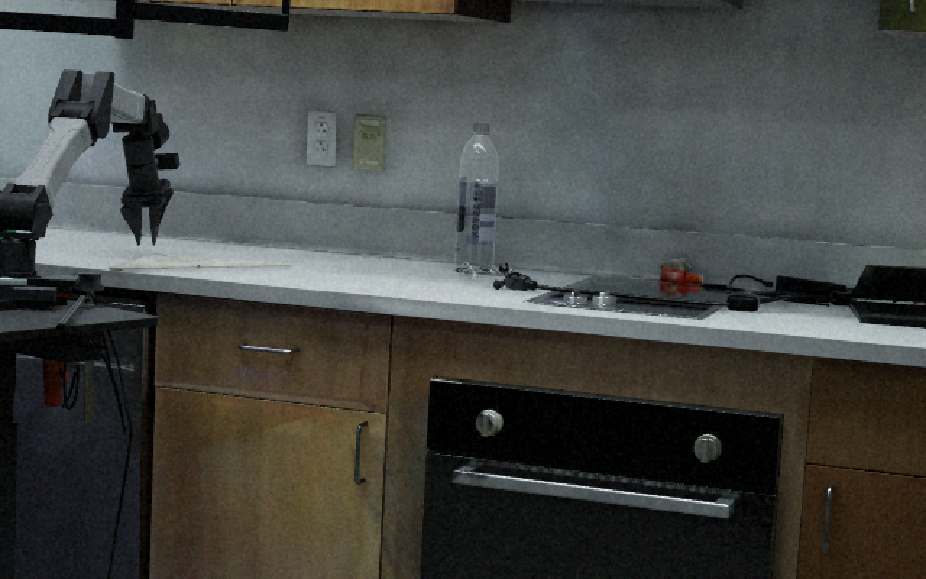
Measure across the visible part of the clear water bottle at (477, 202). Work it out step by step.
Actual size ≈ 7.6 cm
Endpoints: (457, 201), (496, 203)
Size in the image = √((496 - 457)² + (203 - 201)²) = 39 px
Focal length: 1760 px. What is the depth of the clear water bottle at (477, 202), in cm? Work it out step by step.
Depth = focal length · actual size / size in the image = 1760 · 7.6 / 39 = 343.0 cm
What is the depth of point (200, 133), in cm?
380.7
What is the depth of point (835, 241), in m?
3.390
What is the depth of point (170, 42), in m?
3.809
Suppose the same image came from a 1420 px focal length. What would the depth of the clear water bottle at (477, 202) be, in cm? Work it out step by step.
Depth = focal length · actual size / size in the image = 1420 · 7.6 / 39 = 276.7 cm
